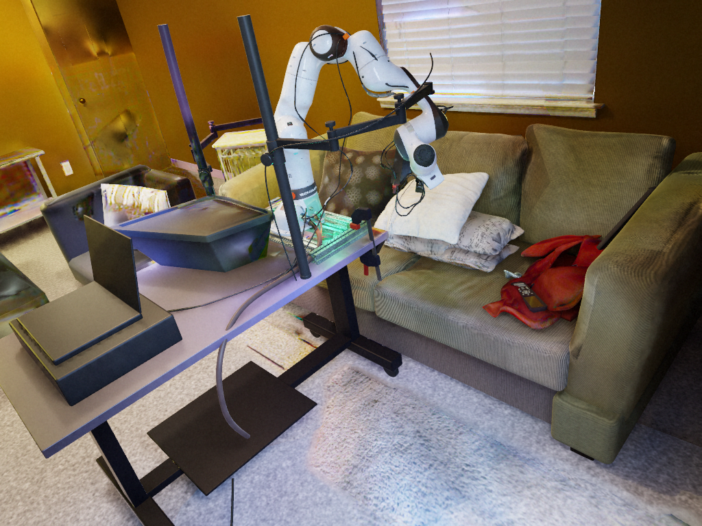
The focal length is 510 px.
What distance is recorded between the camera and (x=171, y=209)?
1.90 m

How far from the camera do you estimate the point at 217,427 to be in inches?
75.65

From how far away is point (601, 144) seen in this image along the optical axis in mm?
1921

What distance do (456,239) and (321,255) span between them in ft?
2.00

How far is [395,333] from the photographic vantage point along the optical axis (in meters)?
2.23

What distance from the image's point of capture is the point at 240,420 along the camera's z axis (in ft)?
6.34

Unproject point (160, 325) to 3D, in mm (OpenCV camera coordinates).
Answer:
(-519, 171, 1397)

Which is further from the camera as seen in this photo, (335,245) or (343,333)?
(343,333)

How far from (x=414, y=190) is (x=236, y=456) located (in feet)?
4.24

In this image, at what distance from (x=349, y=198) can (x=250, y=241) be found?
3.163 ft

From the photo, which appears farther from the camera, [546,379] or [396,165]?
[396,165]

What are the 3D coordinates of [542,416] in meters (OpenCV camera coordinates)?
(0.685, 0.550, 1.832)

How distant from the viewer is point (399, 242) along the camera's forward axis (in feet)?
7.59

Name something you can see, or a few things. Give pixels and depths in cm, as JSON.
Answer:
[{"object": "remote control", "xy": [535, 307], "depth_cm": 171.7}, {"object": "tub", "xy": [190, 223], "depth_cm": 175.1}, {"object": "red cloth", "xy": [554, 276], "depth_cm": 173.7}]

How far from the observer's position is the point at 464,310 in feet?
6.10

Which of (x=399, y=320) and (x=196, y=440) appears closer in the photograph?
(x=196, y=440)

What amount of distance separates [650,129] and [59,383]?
7.561ft

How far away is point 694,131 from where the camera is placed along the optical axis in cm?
202.3
